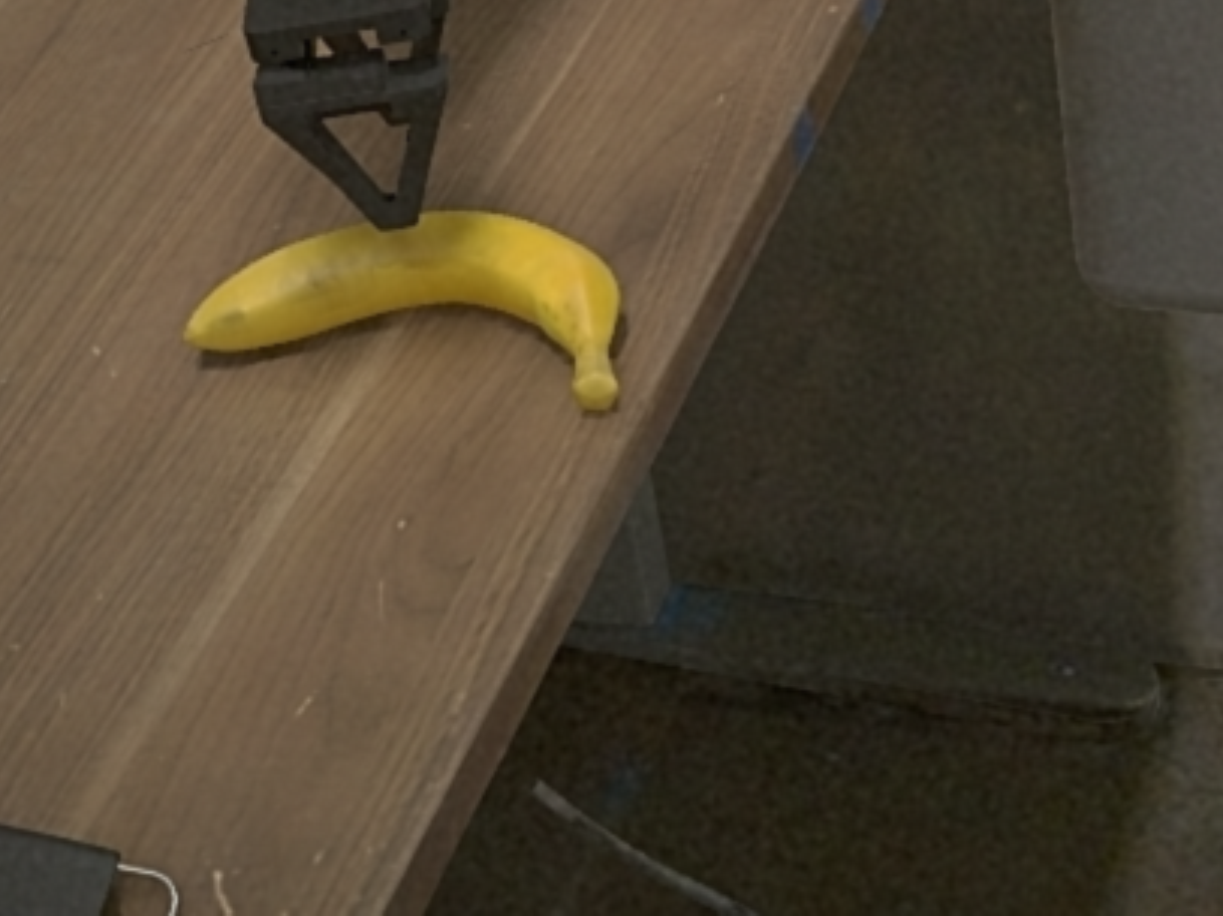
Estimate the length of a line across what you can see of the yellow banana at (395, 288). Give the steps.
Real size ≈ 14.2 cm
Endpoints: (248, 265), (613, 323)
Apparent size = √((613 − 248)² + (323 − 265)²) = 370 px
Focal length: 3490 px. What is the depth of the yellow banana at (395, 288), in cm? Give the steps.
Distance = focal length × real size ÷ apparent size = 3490 × 14.2 ÷ 370 = 133.9 cm
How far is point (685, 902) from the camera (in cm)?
225.3
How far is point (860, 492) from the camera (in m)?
2.375
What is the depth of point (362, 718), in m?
1.142
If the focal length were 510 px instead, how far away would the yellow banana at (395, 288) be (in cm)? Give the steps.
Distance = focal length × real size ÷ apparent size = 510 × 14.2 ÷ 370 = 19.6 cm
